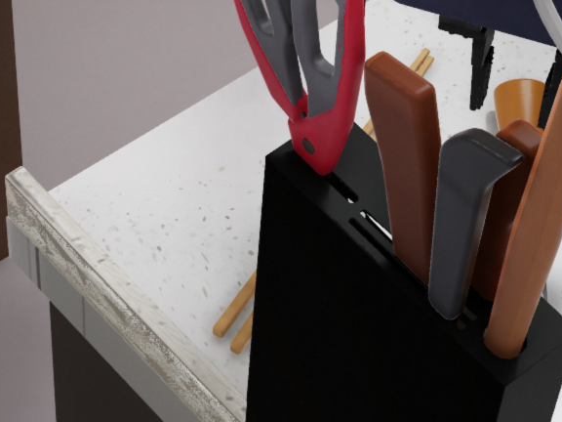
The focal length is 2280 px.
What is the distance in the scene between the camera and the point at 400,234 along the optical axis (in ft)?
3.12

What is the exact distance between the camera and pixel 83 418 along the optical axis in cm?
140.2

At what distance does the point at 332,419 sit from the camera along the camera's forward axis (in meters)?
1.10

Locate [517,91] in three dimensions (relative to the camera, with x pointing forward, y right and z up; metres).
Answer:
(1.346, 0.140, 0.070)

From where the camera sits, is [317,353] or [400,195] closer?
[400,195]

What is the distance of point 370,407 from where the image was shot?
1.05 metres

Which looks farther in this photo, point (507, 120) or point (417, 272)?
point (507, 120)

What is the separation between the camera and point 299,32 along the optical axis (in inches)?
36.74

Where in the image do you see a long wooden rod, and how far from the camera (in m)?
(547, 207), 0.857 m

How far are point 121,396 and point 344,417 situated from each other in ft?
0.89

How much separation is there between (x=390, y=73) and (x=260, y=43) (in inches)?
3.60

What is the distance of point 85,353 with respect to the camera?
1333 millimetres

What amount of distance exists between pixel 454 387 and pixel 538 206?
0.14 m

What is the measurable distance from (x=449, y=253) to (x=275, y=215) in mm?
127

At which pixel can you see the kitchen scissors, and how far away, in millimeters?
[320, 147], 974 millimeters

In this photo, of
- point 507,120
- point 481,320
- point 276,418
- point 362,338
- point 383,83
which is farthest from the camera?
point 507,120

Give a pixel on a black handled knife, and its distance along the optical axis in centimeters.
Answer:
(454, 240), 90.8 centimeters

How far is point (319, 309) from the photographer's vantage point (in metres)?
1.04

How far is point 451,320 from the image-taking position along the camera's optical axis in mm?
953

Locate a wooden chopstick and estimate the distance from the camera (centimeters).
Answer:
(224, 325), 126.8 centimeters

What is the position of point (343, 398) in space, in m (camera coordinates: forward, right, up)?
(1.071, 0.030, -0.088)
